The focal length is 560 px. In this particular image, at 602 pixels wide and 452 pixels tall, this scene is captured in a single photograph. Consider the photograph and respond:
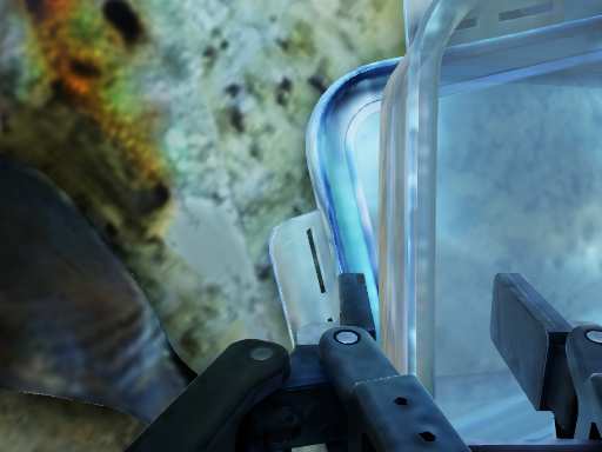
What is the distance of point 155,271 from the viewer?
203 mm

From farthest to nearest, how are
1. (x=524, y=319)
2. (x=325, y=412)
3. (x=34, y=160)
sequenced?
(x=34, y=160), (x=524, y=319), (x=325, y=412)

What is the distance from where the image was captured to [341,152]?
0.211 m

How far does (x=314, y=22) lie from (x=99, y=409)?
6.40 inches

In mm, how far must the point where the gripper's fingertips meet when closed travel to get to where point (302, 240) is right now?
57

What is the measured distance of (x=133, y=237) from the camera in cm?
20.0

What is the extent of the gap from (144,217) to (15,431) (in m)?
0.086

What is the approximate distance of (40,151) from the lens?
0.625ft

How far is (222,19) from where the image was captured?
0.669ft

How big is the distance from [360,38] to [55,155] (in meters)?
0.121

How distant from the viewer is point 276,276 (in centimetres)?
19.8

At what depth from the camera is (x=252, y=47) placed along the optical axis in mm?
207

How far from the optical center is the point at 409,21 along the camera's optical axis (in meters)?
0.215

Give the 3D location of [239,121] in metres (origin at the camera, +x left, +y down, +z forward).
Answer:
(0.023, -0.039, 0.208)

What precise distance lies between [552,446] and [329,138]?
0.457 ft

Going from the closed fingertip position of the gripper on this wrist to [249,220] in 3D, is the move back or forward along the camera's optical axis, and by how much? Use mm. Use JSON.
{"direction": "forward", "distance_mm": 45}

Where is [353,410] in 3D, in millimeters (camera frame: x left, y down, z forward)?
(-9, 32, 98)

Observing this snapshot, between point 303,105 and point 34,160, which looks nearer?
point 34,160

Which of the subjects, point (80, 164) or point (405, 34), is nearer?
point (80, 164)

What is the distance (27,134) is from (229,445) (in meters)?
0.140

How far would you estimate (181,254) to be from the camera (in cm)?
20.5

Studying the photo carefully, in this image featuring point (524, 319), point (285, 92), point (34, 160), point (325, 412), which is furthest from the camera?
point (285, 92)

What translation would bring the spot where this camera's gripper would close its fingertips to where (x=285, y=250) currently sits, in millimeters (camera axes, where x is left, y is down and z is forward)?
(43, -14, 34)

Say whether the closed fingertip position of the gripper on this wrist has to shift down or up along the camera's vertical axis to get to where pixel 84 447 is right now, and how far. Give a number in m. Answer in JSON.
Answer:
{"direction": "down", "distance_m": 0.057}

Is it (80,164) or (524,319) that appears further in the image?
(80,164)

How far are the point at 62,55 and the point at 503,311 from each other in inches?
6.40

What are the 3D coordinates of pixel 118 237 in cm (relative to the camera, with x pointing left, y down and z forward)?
(6.5, 0.4, 19.9)
